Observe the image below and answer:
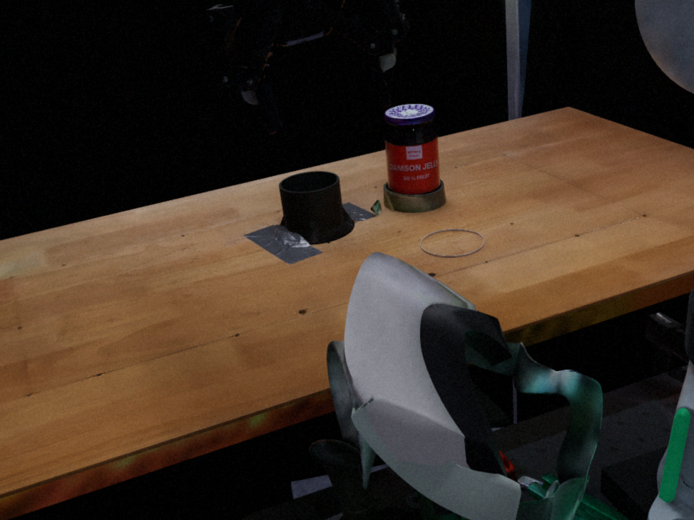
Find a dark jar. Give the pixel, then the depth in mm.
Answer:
(417,157), 1110 mm

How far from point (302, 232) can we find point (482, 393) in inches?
23.55

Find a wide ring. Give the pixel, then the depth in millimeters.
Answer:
(415,202), 1134 millimeters

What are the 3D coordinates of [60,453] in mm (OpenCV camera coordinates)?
(-251, 169, 736)

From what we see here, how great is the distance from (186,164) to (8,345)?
0.648m

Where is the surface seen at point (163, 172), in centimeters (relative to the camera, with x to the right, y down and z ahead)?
(-32.6, -15.7, 149.6)

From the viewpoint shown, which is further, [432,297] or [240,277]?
[240,277]

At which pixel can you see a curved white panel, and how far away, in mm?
(431,390), 457 mm

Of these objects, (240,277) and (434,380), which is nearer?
(434,380)

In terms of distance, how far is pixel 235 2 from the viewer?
624 millimetres

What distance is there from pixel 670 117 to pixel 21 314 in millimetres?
1037

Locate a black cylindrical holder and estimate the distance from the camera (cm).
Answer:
(292, 238), 109.2 cm

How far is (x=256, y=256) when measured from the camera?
1.066m

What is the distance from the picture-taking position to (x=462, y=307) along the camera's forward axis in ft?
1.831

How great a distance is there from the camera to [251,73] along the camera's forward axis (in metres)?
0.641

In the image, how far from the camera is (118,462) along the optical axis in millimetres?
727

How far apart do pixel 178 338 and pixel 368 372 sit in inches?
19.46

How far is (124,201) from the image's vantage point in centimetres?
151.2

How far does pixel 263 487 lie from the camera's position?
1827 millimetres

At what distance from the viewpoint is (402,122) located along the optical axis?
1.093 meters
